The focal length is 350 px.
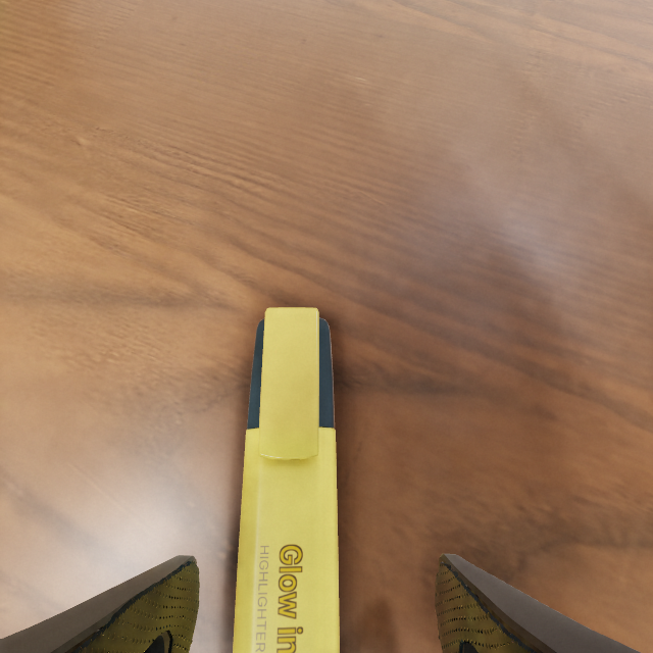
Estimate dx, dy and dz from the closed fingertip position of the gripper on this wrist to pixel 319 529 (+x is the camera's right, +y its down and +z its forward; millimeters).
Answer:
(1, -7, 8)

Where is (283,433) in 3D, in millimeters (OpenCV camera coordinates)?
(-11, 26, 88)

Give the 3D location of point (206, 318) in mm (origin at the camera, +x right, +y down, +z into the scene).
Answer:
(-40, -3, 117)

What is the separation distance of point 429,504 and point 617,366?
0.252 ft

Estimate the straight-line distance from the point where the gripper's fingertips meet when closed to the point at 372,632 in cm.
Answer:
2.7

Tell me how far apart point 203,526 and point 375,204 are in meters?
0.121

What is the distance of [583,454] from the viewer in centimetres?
10.4

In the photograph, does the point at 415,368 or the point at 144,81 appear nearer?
the point at 415,368

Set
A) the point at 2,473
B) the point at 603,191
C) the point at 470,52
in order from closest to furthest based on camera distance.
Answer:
1. the point at 2,473
2. the point at 603,191
3. the point at 470,52

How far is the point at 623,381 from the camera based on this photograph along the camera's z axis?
4.43 inches

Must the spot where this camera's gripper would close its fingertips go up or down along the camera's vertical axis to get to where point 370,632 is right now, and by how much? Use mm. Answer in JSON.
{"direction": "down", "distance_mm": 20}

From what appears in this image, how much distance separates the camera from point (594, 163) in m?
0.149

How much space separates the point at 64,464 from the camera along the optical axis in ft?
0.324

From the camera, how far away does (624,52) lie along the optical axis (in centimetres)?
18.0

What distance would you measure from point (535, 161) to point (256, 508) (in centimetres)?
16.6

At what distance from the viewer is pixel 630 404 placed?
0.110 metres

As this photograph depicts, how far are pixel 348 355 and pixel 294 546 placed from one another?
5.4 centimetres

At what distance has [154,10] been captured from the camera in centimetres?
18.3

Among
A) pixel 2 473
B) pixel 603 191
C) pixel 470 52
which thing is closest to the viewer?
pixel 2 473

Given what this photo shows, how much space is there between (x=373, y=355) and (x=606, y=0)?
25.3 centimetres

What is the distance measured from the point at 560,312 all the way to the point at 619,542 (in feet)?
0.223

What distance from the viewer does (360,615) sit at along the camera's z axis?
8.7 centimetres

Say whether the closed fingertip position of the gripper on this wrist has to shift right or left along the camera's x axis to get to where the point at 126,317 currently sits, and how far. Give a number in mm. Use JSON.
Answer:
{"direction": "left", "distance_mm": 64}

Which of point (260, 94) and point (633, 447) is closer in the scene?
point (633, 447)

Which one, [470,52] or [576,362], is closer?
[576,362]

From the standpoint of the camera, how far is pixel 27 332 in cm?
11.4

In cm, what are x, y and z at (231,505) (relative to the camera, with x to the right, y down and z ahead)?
(-2.6, 4.9, 9.6)
